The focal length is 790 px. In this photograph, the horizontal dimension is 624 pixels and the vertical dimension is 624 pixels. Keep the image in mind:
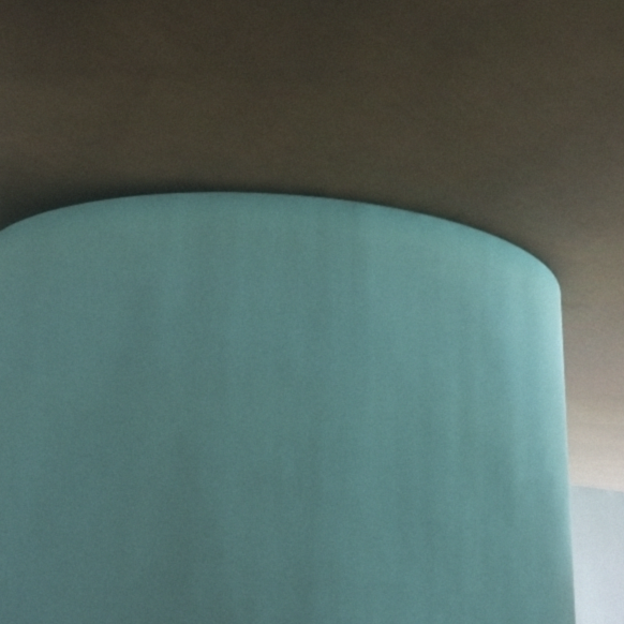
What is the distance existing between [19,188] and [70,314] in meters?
0.011

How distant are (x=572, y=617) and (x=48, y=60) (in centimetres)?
6.1

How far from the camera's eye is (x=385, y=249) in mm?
61

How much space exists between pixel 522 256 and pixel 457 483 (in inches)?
0.87

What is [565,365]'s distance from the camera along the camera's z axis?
11.8cm

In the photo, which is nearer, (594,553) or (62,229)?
(62,229)

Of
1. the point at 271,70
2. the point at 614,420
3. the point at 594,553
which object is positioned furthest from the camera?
the point at 594,553

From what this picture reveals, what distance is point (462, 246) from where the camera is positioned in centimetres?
6.4

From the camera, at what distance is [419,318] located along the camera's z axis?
0.198ft

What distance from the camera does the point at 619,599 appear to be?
0.612 meters

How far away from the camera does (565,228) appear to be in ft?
0.215

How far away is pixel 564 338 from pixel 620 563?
596mm

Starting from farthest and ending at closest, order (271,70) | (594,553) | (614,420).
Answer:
1. (594,553)
2. (614,420)
3. (271,70)

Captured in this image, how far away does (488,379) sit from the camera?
63 millimetres

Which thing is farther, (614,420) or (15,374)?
(614,420)

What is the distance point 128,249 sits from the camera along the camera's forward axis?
60 mm

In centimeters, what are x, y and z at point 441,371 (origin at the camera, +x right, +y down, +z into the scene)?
(1.0, 0.5, 6.0)

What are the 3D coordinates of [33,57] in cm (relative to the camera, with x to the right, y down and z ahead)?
(-1.5, -1.4, 4.4)

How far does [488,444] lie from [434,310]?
0.011 m

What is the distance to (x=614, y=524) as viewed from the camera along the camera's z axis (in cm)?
62.8

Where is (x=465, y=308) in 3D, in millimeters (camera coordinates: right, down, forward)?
(12, 0, 63)

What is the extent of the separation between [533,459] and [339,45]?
0.128ft

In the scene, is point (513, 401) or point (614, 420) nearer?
point (513, 401)
